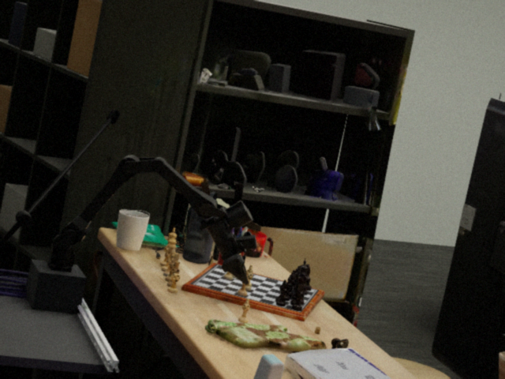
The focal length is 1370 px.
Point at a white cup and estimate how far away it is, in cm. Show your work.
Position in the image: (132, 241)
Edge pixels: (116, 227), (145, 232)
Size in the image = sqrt((145 - 116)^2 + (232 - 227)^2) = 29 px
Physical size ≈ 9.2 cm
Distance = focal length * physical size / size in the image = 1370 * 9.2 / 29 = 434.6 cm
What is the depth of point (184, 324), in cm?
368.7
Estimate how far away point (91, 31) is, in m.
4.857
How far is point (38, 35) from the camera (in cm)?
528.6
